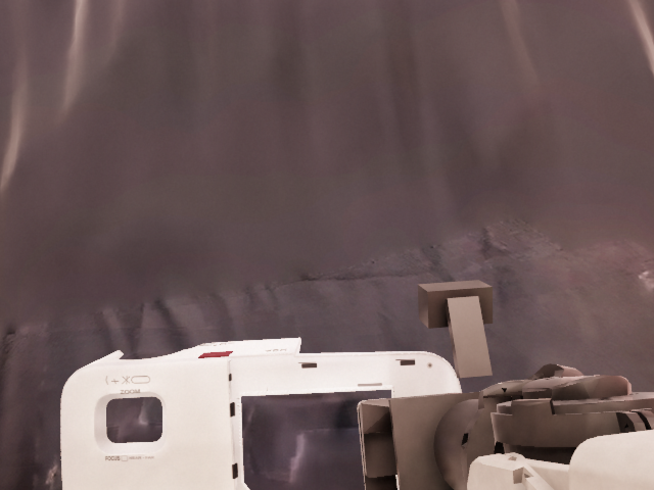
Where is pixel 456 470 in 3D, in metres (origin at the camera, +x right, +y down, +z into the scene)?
(0.067, 0.117, 0.251)

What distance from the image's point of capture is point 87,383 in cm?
38.8

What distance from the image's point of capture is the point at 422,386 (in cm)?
38.4

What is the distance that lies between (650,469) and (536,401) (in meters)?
0.06

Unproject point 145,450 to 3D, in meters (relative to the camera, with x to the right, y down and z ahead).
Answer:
(-0.146, 0.166, 0.385)

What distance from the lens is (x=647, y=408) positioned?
0.509 feet

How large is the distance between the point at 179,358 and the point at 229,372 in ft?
0.14

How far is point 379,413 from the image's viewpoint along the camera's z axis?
0.31m

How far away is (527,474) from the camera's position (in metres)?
0.15

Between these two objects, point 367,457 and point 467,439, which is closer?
point 467,439

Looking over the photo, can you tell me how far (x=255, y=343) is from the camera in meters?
0.43

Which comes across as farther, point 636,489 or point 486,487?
point 486,487

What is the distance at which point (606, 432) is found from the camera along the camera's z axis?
0.503 ft

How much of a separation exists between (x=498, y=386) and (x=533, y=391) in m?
0.05

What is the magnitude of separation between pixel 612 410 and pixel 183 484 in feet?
1.10

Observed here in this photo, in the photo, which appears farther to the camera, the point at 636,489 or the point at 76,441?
the point at 76,441

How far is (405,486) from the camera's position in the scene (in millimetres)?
283

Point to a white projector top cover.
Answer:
(183, 456)
